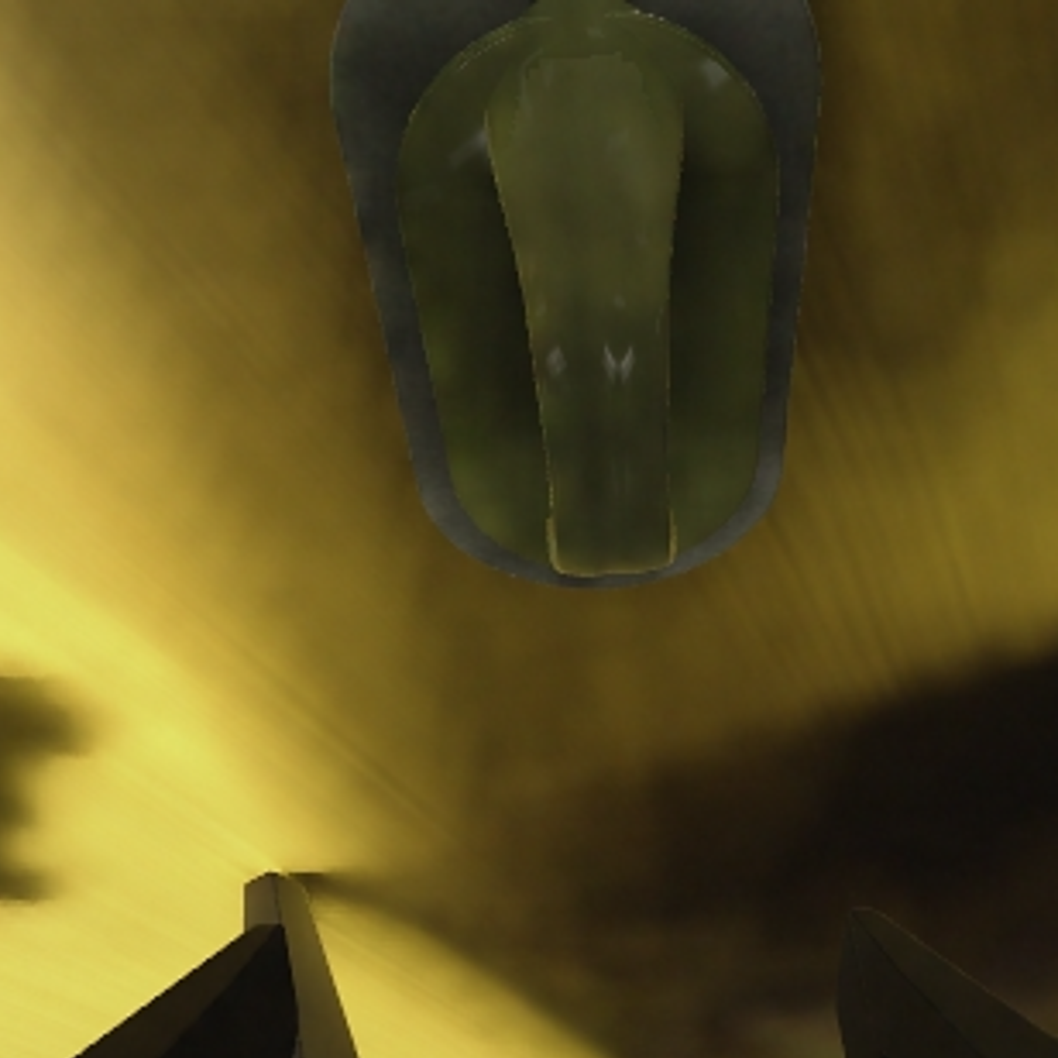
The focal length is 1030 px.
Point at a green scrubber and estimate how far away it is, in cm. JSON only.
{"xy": [633, 173], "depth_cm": 15.4}
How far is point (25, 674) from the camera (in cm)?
28.2
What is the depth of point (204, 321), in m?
0.21
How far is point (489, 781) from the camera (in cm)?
33.2
